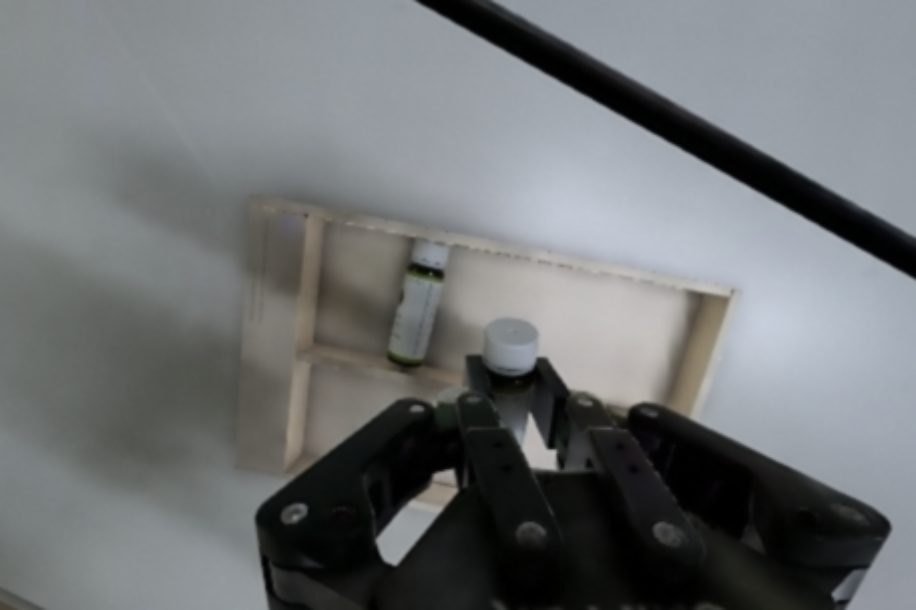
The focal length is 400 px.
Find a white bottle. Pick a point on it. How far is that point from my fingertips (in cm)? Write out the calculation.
Where the fingertips would meet: pixel (504, 377), depth ≈ 17.4 cm
White bottle: pixel (420, 285), depth ≈ 23.7 cm
Ahead = object depth - fingertip depth = 23.7 - 17.4 = 6.3 cm
Right of the fingertips ≈ -4.1 cm
Down from the fingertips ≈ -4.9 cm
Total distance = √(ahead² + right² + down²) = √(6.3² + (-4.1)² + (-4.9)²) = 9.0 cm
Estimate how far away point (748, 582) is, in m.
0.072
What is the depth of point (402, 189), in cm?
25.1
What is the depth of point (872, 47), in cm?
21.3
